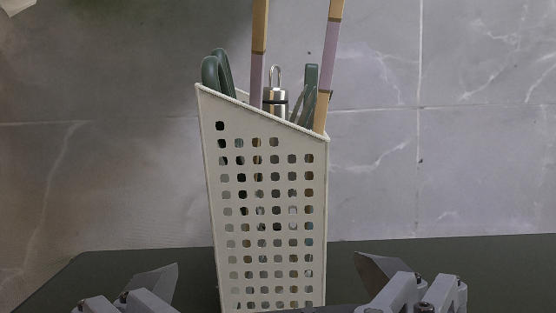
> Calculate the end-effector-frame translation, excluding approach, that aligns the gripper with the green handled kitchen scissors at (220, 80). Roughly is fine.
3 cm to the left, 10 cm up
> which way in the cam pic up or down so the jaws face the wooden chopstick at (324, 98)
Up
> In the wrist view, how should the gripper be shifted to sit in line with the perforated utensil holder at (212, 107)? Roughly is fine.
3 cm to the left, 8 cm up
> Horizontal alignment with the wooden chopstick at (324, 98) requires moving which way, left or right?
Right
> For the fingertips to meet the surface at (552, 272), what sideways, vertical and forward/back shift is required? Roughly is fine.
25 cm to the right, 6 cm down, 13 cm forward
> How far should you strafe to line up with the surface at (434, 256)? Roughly is fine.
17 cm to the right
> How deep is the green handled kitchen scissors at (220, 80) relative to the fingertips, in the gripper's pointing direction? Roughly is fine.
6 cm
> How far away does the wooden chopstick at (324, 98) sit from the point where this was shot? Roughly is fine.
24 cm
